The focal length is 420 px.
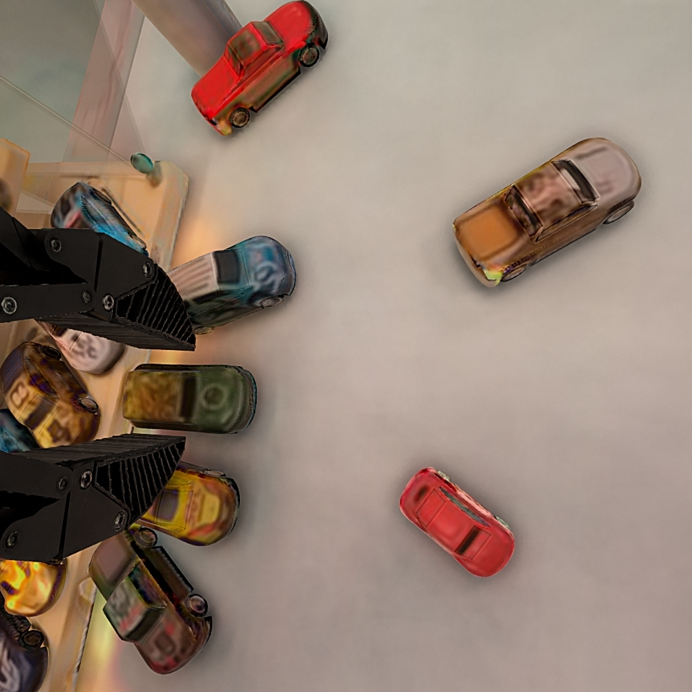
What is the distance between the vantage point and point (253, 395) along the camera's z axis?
0.631 ft

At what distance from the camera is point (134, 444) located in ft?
0.517

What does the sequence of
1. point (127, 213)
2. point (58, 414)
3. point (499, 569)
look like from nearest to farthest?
1. point (499, 569)
2. point (58, 414)
3. point (127, 213)

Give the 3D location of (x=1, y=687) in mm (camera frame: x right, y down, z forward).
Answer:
(-155, 153, 190)

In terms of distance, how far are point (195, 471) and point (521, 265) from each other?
0.526 ft

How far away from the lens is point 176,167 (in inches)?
8.65

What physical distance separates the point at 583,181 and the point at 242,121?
0.540 feet

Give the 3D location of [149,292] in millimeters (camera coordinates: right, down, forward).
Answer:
(-70, -19, 152)

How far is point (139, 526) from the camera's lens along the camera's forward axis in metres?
0.203

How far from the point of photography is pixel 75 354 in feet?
0.660

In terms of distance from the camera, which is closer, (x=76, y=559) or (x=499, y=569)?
(x=499, y=569)

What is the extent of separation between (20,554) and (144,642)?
11.1cm

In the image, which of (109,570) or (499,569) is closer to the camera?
(499,569)

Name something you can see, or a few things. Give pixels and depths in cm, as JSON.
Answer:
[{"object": "dark red toy car", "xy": [167, 613], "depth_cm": 17.9}, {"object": "brown toy car", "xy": [517, 222], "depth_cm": 15.1}, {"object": "green toy car", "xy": [180, 394], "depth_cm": 18.4}]

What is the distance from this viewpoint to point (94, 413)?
8.07 inches

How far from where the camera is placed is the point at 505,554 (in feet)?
0.477

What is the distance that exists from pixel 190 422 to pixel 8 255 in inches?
4.01

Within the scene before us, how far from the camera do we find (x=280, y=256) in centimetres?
19.0
